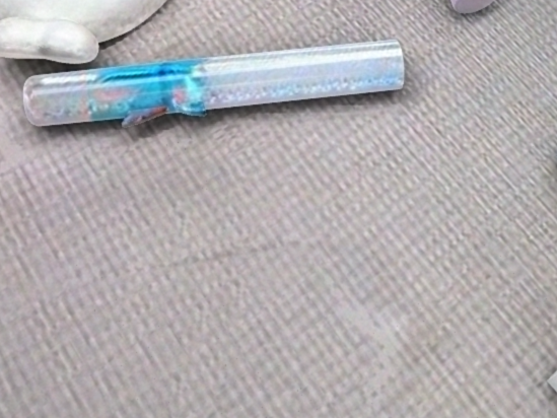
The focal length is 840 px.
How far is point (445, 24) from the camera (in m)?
0.769
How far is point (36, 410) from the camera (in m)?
0.584
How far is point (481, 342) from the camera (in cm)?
62.7
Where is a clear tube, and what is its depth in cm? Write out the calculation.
Pixel: (216, 81)
Endpoints: (24, 107), (403, 67)
Apparent size = √((403 − 24)² + (107 − 67)²) = 381 px
Physical size ≈ 30.5 cm
Depth = focal length × physical size / apparent size = 840 × 30.5 / 381 = 67.2 cm
